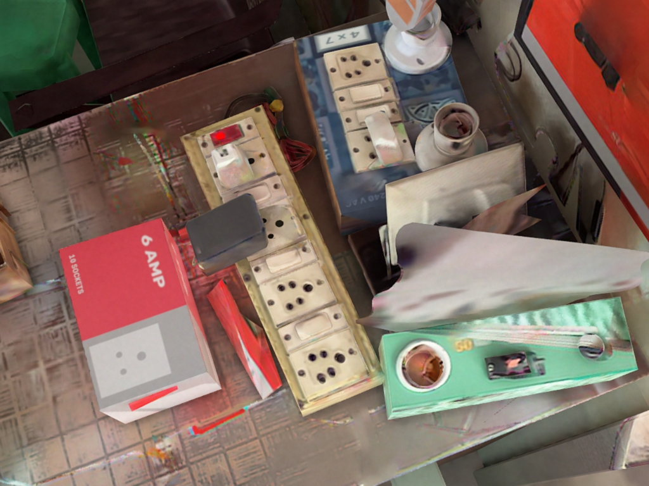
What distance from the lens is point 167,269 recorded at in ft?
2.14

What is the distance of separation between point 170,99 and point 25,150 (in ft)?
0.53

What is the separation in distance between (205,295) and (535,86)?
0.39 meters

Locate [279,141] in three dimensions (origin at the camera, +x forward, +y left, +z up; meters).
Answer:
(0.765, 0.046, 0.105)

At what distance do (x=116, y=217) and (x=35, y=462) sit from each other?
0.25m

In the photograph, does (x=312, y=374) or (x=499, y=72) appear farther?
(x=499, y=72)

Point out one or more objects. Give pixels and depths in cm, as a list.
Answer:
- dark grey charger plug (236, 238): 64.2 cm
- flat red packet (232, 319): 69.7 cm
- cable hank (272, 103): 77.5 cm
- extension socket board (288, 310): 66.1 cm
- brownish pointed flat scrap (499, 222): 62.8 cm

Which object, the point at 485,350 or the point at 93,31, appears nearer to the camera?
the point at 485,350

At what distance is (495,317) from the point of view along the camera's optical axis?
63.4 centimetres

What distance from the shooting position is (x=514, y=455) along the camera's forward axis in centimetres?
128.3

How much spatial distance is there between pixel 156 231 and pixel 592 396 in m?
0.43

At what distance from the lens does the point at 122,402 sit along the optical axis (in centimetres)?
61.2

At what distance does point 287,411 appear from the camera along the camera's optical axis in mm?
683

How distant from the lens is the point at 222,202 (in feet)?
2.32

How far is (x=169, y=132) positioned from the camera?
31.02 inches

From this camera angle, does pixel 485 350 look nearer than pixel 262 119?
Yes

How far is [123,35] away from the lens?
4.246 ft

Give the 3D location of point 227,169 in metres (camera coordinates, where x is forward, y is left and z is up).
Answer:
(0.675, 0.089, 0.067)
